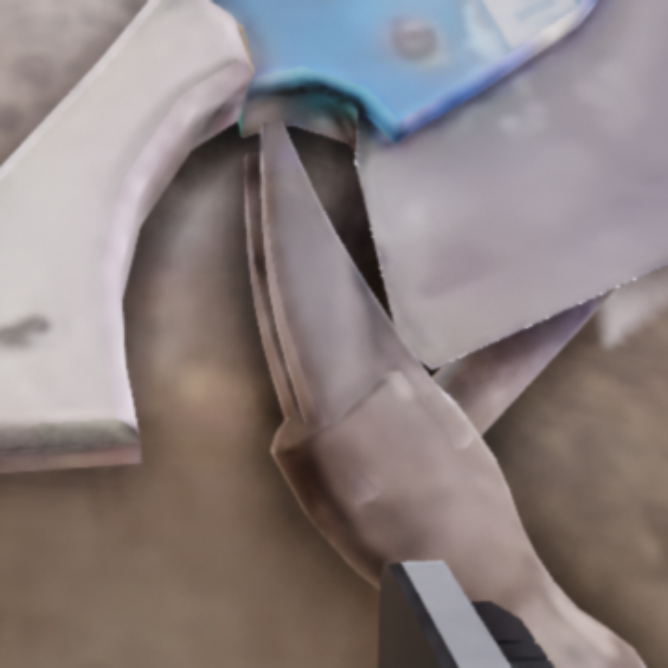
What is the vertical displacement of pixel <21, 71> from the gripper axis in the gripper frame?
Up: 6.6 centimetres.
Checking: how far is pixel <21, 71> from my camera right now?
About 25.6 centimetres.
Is the fingertip distance to pixel <182, 576> shorter than 4 centimetres? True or false?
False.
